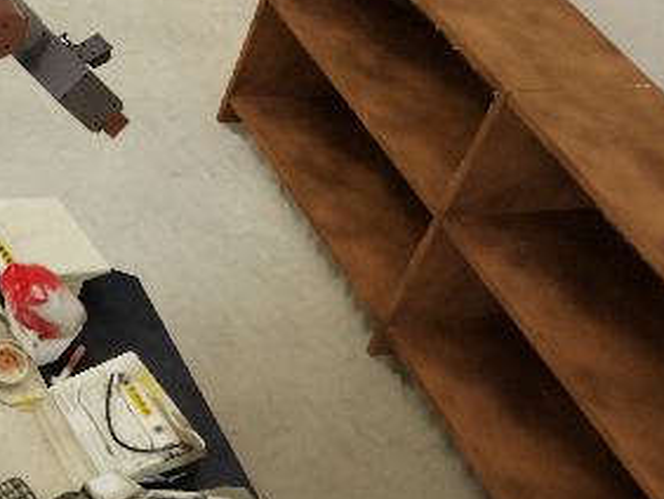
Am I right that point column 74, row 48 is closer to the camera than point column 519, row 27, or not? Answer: yes
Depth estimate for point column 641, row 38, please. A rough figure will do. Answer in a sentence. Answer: Point column 641, row 38 has a depth from the camera of 2.3 m.
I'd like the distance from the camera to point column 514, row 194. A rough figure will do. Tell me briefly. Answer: The camera depth at point column 514, row 194 is 2.3 m.
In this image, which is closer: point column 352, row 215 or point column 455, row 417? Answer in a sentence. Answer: Between point column 352, row 215 and point column 455, row 417, the one that comes first in depth is point column 455, row 417.
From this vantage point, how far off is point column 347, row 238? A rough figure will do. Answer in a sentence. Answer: The range from the camera to point column 347, row 238 is 2.5 m.
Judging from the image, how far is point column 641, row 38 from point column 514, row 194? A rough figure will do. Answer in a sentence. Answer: The distance of point column 641, row 38 from point column 514, row 194 is about 0.4 m.
